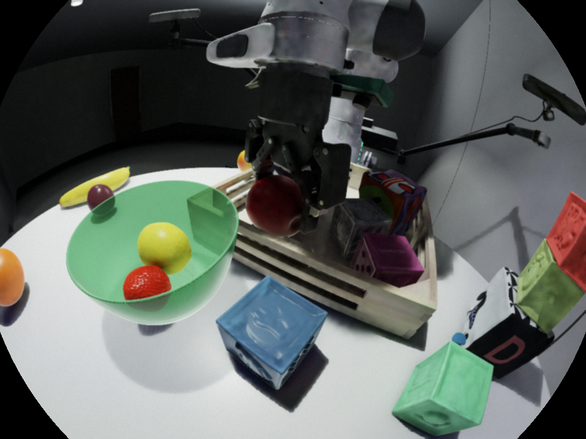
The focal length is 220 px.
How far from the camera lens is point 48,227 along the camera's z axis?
205 millimetres

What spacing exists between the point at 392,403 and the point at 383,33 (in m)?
0.360

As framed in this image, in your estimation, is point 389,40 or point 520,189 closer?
point 389,40

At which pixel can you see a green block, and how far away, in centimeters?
(456, 391), 8.1 centimeters

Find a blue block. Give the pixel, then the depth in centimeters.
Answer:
(286, 334), 12.2 centimeters

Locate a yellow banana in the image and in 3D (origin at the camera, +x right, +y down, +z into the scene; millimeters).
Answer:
(79, 195), at (-397, -44, 261)

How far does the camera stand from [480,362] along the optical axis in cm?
9.4

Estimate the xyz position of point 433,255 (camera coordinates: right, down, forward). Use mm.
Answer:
(153, 39, 199)

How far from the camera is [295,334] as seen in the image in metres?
0.122

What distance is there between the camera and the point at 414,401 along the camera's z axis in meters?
0.096

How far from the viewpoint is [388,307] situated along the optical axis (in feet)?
0.534

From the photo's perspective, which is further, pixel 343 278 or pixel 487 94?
pixel 487 94

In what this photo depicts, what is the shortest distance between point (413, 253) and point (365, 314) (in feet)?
0.255

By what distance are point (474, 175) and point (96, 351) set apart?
1699 millimetres

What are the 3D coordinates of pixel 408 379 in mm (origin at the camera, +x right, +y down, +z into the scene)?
(102, 140, 134)

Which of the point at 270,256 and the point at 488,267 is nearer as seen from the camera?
the point at 270,256

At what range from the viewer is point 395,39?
6.39 inches

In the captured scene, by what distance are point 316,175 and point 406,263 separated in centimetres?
13.0

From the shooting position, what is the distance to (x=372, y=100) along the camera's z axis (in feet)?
0.689

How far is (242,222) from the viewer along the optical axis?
0.209 meters
